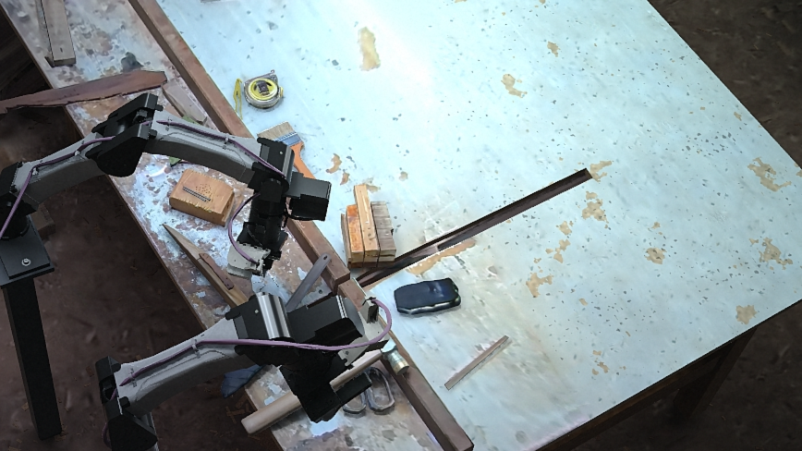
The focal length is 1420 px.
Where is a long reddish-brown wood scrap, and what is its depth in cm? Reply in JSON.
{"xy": [64, 98], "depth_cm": 271.9}
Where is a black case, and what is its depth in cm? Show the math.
Pixel: (410, 299)
Opposite edges: (395, 301), (458, 292)
Span in pixels = √((458 - 395)² + (301 - 292)²) = 64 px
True span ≈ 11.7 cm
Depth = focal length · true span / span in pixels = 1420 · 11.7 / 64 = 259.6 cm
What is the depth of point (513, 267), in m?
2.64
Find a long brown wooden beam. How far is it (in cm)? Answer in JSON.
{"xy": [211, 103], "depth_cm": 270.8}
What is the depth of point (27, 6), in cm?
284.2
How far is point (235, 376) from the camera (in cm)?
242.9
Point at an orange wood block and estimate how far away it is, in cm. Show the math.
Pixel: (222, 204)
Opposite edges: (174, 186), (232, 206)
Span in pixels = √((232 - 174)² + (206 - 186)²) = 61 px
True span ≈ 11.1 cm
Depth = focal length · true span / span in pixels = 1420 · 11.1 / 61 = 258.4 cm
